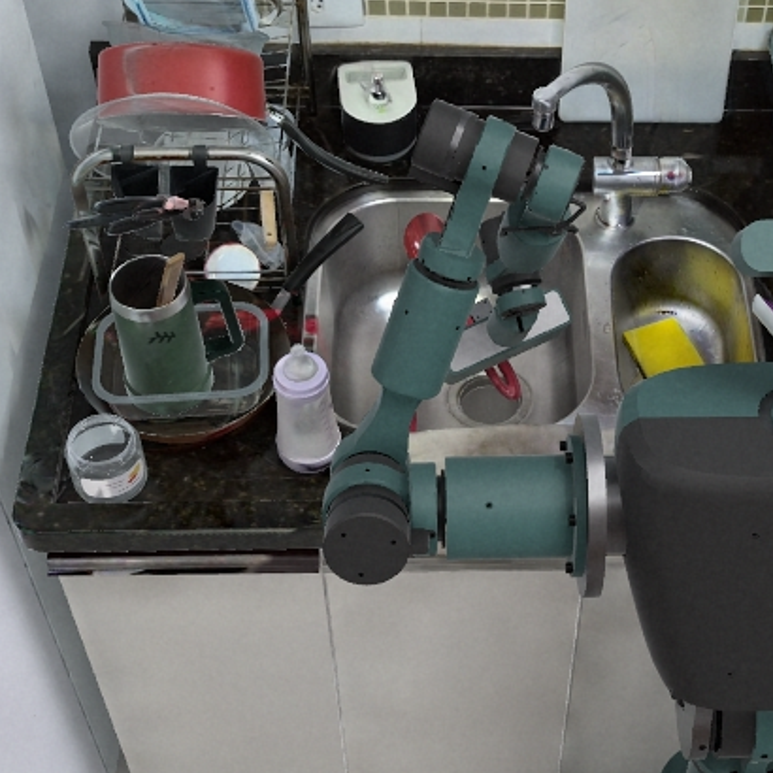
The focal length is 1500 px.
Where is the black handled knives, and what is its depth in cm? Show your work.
Position in the image: (114, 210)
Edge pixels: (62, 226), (201, 200)
Span in pixels = sqrt((201 - 62)^2 + (226 - 200)^2) = 141 px
Actual span: about 14.5 cm
Distance = focal length * actual span / span in pixels = 1500 * 14.5 / 141 = 154.3 cm
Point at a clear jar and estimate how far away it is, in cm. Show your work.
Position in the image: (97, 453)
Edge pixels: (94, 414), (116, 503)
Span in pixels = sqrt((116 - 94)^2 + (503 - 414)^2) = 92 px
Actual span: about 10.2 cm
Distance = focal length * actual span / span in pixels = 1500 * 10.2 / 92 = 166.3 cm
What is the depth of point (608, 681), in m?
1.988
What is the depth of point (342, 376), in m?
2.053
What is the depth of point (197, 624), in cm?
183.4
